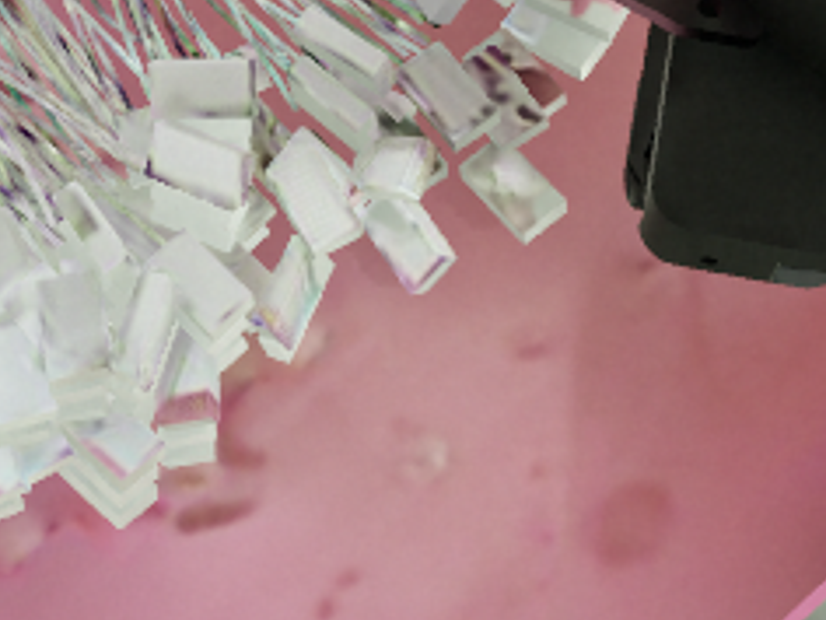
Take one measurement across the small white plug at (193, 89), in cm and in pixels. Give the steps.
True size ≈ 2.1 cm
Opposite edges: (151, 91), (255, 87)
Size in the image = sqrt((255 - 151)^2 + (91 - 87)^2) = 104 px
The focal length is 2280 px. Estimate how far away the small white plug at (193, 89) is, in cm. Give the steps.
Depth = focal length * true size / size in the image = 2280 * 2.1 / 104 = 46.0 cm
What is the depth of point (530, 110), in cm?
46.5
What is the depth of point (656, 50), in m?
0.332
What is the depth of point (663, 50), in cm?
32.9
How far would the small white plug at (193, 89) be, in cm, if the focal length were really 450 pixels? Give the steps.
Depth = focal length * true size / size in the image = 450 * 2.1 / 104 = 9.1 cm
